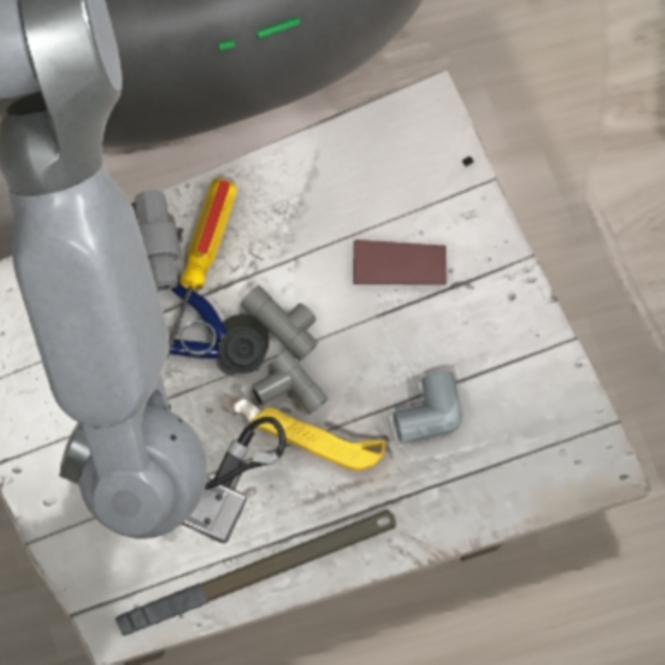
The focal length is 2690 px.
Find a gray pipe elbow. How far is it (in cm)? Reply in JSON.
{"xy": [429, 417], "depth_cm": 237.1}
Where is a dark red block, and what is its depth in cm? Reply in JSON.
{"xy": [379, 264], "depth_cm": 243.5}
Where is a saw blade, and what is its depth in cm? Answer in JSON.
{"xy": [188, 600], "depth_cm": 233.4}
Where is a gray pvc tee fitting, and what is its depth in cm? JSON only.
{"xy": [262, 391], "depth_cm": 237.7}
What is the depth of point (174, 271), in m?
2.40
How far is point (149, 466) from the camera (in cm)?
196.2
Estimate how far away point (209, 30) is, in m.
2.47
